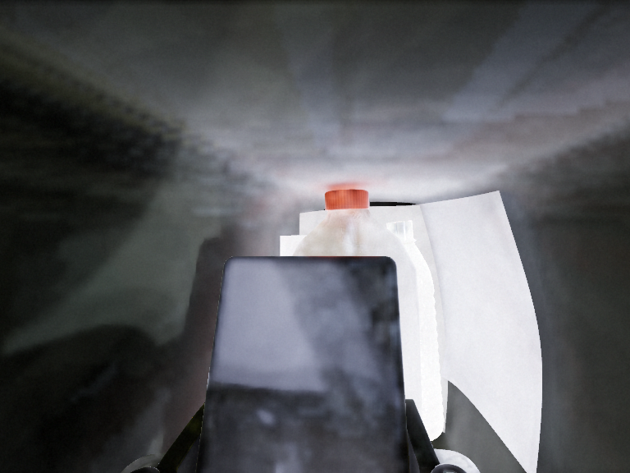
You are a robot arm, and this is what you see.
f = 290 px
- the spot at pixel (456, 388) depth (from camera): 13.8 inches
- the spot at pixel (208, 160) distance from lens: 5.3 inches
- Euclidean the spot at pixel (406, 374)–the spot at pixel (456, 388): 6.6 inches
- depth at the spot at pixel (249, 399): 4.2 inches
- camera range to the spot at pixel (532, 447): 7.6 inches
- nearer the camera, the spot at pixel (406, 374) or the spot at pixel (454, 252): the spot at pixel (406, 374)
